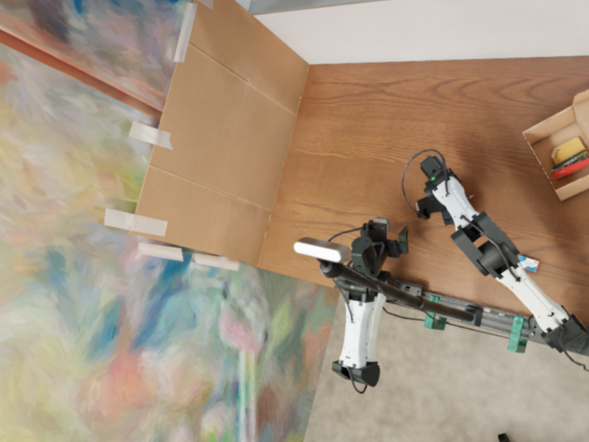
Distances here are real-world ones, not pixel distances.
How far would I have to move to get from the point at (490, 340) to the point at (478, 263) in a straight line?
1.14 metres
Can you measure the point at (357, 82) to the point at (553, 65)?
0.63 metres
How far off is the point at (303, 9) from whoever took this picture?
1.62 metres
What is the depth separation between the point at (478, 263) and the point at (291, 242), the farther of the two?
0.73 metres
Which object, the point at (490, 340) or the point at (553, 65), has more distance to the camera?
the point at (490, 340)
Is the point at (555, 395) at less than 1 metre from the camera?
no
